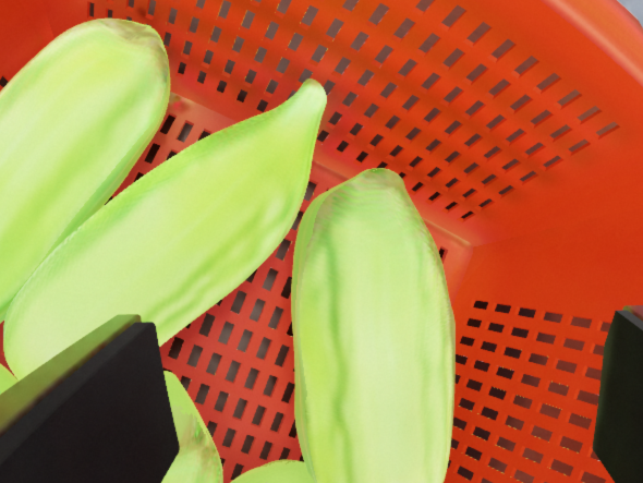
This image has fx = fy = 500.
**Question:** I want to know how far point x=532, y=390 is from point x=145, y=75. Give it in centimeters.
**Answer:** 15.1

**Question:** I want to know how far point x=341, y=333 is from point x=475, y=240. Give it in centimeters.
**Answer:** 8.4

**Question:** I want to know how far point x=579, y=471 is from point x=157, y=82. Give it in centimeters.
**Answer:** 16.6

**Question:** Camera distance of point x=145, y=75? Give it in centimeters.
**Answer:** 13.3

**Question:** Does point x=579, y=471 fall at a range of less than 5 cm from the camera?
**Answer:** No.

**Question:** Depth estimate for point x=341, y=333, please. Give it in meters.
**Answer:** 0.136

